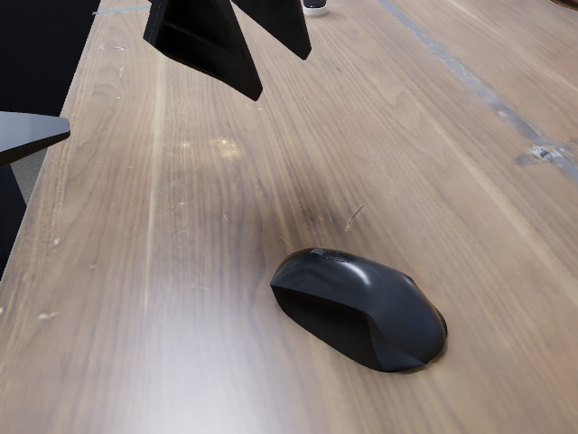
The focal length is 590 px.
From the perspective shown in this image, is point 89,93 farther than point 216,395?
Yes

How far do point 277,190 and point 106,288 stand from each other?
0.554 feet

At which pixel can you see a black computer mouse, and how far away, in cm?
(339, 315), 36.4 cm

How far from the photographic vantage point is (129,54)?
0.809 metres

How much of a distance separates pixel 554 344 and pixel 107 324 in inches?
11.20

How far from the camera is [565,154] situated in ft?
1.737

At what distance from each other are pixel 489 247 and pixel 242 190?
21.1cm

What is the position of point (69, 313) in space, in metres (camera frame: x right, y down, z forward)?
(-0.151, 0.066, 0.403)

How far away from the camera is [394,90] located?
2.168ft

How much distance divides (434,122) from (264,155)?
0.586 ft

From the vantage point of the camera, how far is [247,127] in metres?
0.610

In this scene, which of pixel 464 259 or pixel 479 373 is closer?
pixel 479 373

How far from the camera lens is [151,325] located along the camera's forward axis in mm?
388

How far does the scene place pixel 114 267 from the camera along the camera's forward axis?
0.440m

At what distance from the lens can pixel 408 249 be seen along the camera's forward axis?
0.436 metres

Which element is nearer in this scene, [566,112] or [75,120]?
[566,112]

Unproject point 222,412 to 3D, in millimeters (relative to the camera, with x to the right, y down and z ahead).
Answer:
(-37, 110, 330)

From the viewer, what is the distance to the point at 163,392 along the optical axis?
13.54 inches
